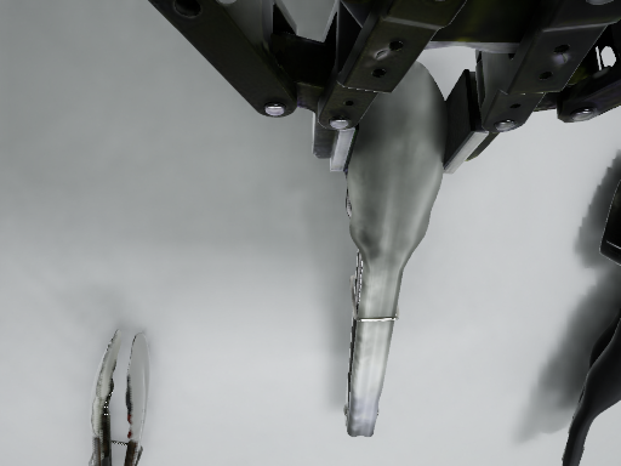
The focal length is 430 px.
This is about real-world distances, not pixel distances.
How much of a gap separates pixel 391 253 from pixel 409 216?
0.68 inches

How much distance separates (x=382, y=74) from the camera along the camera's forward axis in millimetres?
91

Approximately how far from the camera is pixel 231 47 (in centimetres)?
9.1

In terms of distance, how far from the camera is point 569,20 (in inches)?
2.83

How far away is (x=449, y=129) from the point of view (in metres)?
0.148

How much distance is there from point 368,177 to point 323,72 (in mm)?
48

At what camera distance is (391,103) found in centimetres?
14.3

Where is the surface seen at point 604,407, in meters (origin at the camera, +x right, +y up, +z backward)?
(0.163, -0.096, -0.236)

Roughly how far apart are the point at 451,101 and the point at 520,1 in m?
0.067

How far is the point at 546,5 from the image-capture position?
0.074 meters

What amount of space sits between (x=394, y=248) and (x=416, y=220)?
0.047 feet

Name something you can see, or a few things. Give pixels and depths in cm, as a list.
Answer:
- silver utensil (392, 219): 16.1 cm

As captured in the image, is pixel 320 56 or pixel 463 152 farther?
pixel 463 152

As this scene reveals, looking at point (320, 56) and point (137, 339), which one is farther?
point (137, 339)

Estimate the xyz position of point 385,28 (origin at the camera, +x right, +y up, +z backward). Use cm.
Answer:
(1.4, 3.7, -7.7)

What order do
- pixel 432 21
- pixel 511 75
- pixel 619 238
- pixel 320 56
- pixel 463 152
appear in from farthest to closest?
pixel 619 238, pixel 463 152, pixel 320 56, pixel 511 75, pixel 432 21

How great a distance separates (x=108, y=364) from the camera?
0.827ft

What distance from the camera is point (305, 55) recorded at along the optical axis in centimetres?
11.4
